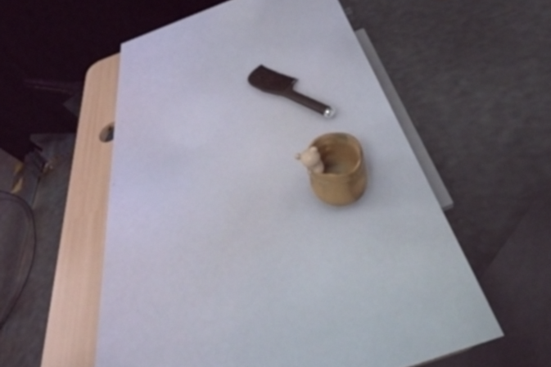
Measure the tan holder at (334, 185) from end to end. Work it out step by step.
True size ~ 10.2 cm
Endpoints: (319, 136), (354, 202)
Apparent size = sqrt((354 - 319)**2 + (202 - 136)**2) = 75 px
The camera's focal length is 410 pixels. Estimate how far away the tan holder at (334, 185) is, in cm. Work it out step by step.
Depth = focal length * true size / apparent size = 410 * 10.2 / 75 = 55.8 cm
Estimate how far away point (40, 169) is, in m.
1.677
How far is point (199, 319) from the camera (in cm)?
53.8
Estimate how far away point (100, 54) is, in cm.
179.4
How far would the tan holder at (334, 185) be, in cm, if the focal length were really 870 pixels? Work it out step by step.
Depth = focal length * true size / apparent size = 870 * 10.2 / 75 = 118.3 cm
